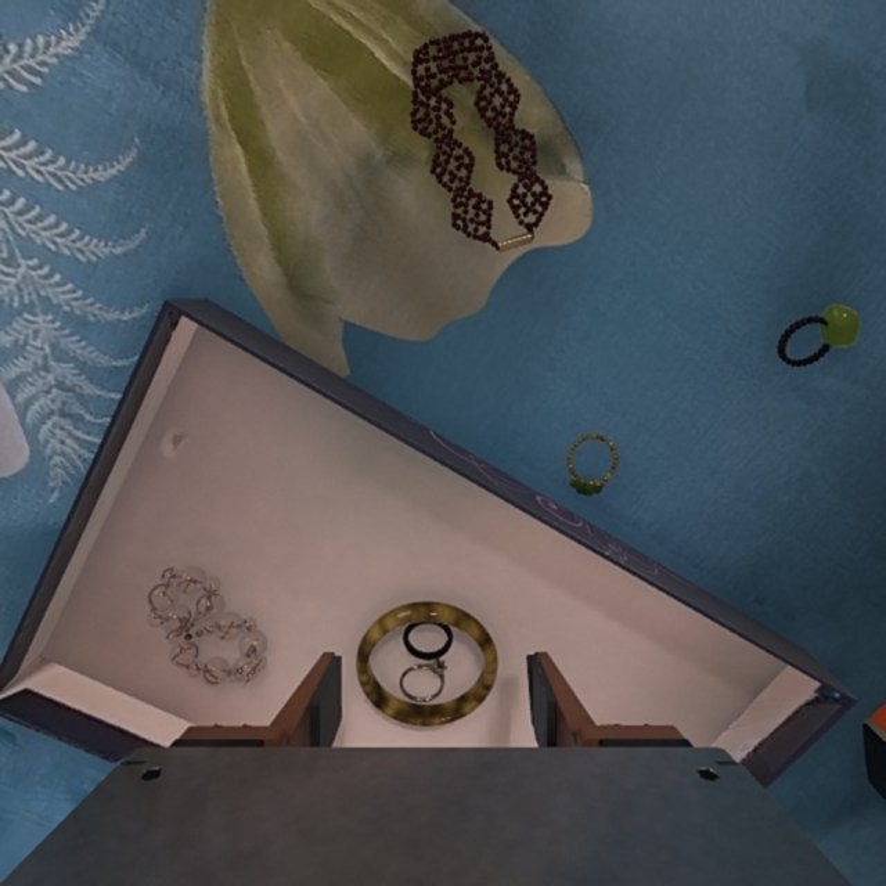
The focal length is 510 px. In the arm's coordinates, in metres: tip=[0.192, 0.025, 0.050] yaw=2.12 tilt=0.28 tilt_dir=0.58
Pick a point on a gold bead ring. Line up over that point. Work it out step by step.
Gold bead ring: at (598, 485)
Going straight down, the gripper lands at: (435, 626)
Gap right in the picture ≈ 0.066 m
Gap up in the picture ≈ 0.071 m
Picture right, in the arm's axes = (cos(yaw), sin(yaw)) = (cos(2.12), sin(2.12)) = (-0.522, 0.853)
Picture up, in the arm's axes = (-sin(yaw), cos(yaw)) = (-0.853, -0.522)
Move = gap right * picture right + gap up * picture up = 0.066 * (-0.522, 0.853) + 0.071 * (-0.853, -0.522) = (-0.095, 0.019) m
Target = tip + move = (0.192, 0.025) + (-0.095, 0.019) = (0.097, 0.044) m
Length of the move = sqrt((-0.095)^2 + 0.019^2) = 0.097 m
Lined up before moving (within 0.02 m)? 0.097 >= 0.02, so no
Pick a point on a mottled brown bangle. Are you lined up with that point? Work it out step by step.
Mottled brown bangle: at (476, 630)
Going straight down, the gripper lands at: (435, 626)
Gap right in the picture ≈ 0.018 m
Gap up in the picture ≈ 0.006 m
Picture right, in the arm's axes = (cos(yaw), sin(yaw)) = (cos(2.12), sin(2.12)) = (-0.522, 0.853)
Picture up, in the arm's axes = (-sin(yaw), cos(yaw)) = (-0.853, -0.522)
Move = gap right * picture right + gap up * picture up = 0.018 * (-0.522, 0.853) + 0.006 * (-0.853, -0.522) = (-0.015, 0.012) m
Target = tip + move = (0.192, 0.025) + (-0.015, 0.012) = (0.177, 0.037) m
Length of the move = sqrt((-0.015)^2 + 0.012^2) = 0.019 m
Lined up (within 0.02 m)? 0.019 < 0.02, so yes
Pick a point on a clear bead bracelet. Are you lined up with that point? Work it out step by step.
Clear bead bracelet: at (186, 582)
Going straight down, the gripper lands at: (435, 626)
Gap right in the picture ≈ -0.103 m
Gap up in the picture ≈ 0.031 m
Picture right, in the arm's axes = (cos(yaw), sin(yaw)) = (cos(2.12), sin(2.12)) = (-0.522, 0.853)
Picture up, in the arm's axes = (-sin(yaw), cos(yaw)) = (-0.853, -0.522)
Move = gap right * picture right + gap up * picture up = -0.103 * (-0.522, 0.853) + 0.031 * (-0.853, -0.522) = (0.027, -0.104) m
Target = tip + move = (0.192, 0.025) + (0.027, -0.104) = (0.219, -0.079) m
Length of the move = sqrt(0.027^2 + (-0.104)^2) = 0.107 m
Lined up (within 0.02 m)? 0.107 >= 0.02, so no
